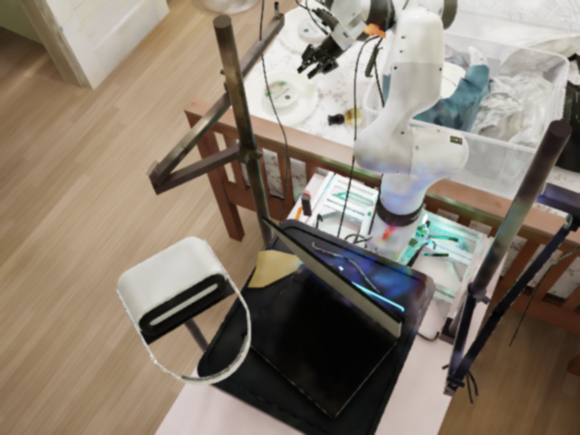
1. Can you tell how far the yellow-tan sheet at (286, 264) is from the camera? Use a full sentence.
The yellow-tan sheet at (286, 264) has a depth from the camera of 1.34 m.
2. The laptop at (337, 341) closer than the white rounded box at (149, 287)? (Y/N)
N
3. In the actual world, the white rounded box at (149, 287) is how far from the spot at pixel (467, 304)? Use a full sentence.
The distance from the white rounded box at (149, 287) to the spot at pixel (467, 304) is 0.65 m.
4. Pick the nearer of the spot at pixel (434, 382) and the spot at pixel (267, 3). Use a full sentence.
Looking at the spot at pixel (434, 382) and the spot at pixel (267, 3), the camera sits closer to the spot at pixel (434, 382).
5. From this vantage point, how far off is the spot at pixel (43, 35)? Use a full sentence.
Looking through the camera, the spot at pixel (43, 35) is about 2.87 m away.
